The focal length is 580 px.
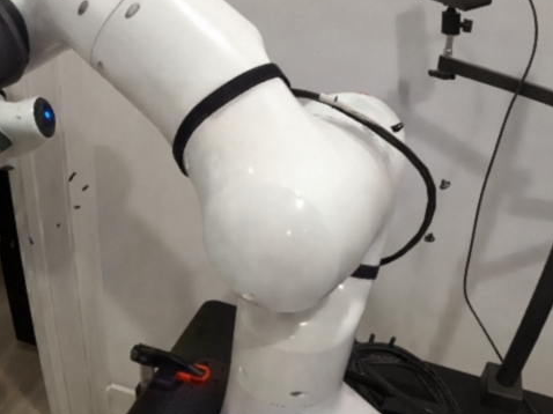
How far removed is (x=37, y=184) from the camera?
43.66 inches

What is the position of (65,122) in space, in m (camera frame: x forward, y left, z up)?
(1.040, 0.397, 0.169)

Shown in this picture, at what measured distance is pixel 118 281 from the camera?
1371 millimetres

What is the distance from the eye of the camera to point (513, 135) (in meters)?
0.997

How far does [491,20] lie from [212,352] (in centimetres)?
71.3

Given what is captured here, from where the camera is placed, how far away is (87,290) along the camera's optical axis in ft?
4.188

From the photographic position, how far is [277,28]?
1007mm

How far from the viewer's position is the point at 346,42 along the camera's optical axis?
3.256 ft

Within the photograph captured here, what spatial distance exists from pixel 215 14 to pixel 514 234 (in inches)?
34.41

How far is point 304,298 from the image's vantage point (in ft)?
1.139

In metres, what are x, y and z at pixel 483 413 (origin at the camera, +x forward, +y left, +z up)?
(0.763, -0.307, -0.287)

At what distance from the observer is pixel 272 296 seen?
34.6 centimetres

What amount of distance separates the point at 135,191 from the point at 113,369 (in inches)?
23.47

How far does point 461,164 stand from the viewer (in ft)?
3.435

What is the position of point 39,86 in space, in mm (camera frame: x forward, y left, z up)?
(1001, 435, 236)
